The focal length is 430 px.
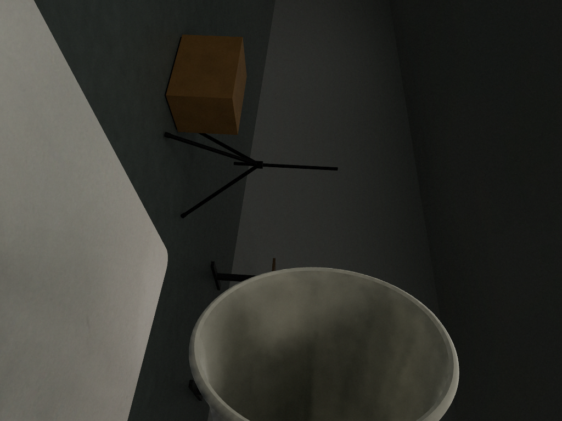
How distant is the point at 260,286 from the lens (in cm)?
15.9

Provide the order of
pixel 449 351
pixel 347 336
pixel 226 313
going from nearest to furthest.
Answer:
pixel 449 351 → pixel 226 313 → pixel 347 336

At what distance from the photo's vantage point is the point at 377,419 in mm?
169

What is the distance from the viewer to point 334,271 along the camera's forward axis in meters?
0.164

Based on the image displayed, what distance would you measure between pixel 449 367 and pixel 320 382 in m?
0.076

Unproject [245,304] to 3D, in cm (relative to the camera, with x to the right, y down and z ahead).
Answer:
(-1.3, 3.4, 15.7)

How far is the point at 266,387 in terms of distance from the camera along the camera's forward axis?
0.178 m

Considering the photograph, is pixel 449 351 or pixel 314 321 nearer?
pixel 449 351

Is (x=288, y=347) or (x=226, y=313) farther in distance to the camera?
(x=288, y=347)

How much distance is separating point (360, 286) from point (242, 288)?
44 millimetres

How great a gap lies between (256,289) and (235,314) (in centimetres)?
1.2

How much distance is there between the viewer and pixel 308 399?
0.614ft

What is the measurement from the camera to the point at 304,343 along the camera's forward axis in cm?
17.6

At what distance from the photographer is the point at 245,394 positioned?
6.65 inches

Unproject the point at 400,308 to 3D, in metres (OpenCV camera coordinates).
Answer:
(0.042, 0.034, 0.151)

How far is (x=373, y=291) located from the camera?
0.520 feet

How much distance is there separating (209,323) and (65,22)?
1.959 metres

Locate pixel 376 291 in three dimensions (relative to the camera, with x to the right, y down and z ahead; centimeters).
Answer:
(3.5, 2.9, 15.8)

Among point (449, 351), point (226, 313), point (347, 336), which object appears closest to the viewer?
point (449, 351)

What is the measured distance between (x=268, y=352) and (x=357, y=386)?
0.128ft

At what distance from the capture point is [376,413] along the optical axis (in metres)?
0.169

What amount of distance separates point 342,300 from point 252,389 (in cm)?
5.1

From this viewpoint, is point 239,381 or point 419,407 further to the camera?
point 239,381
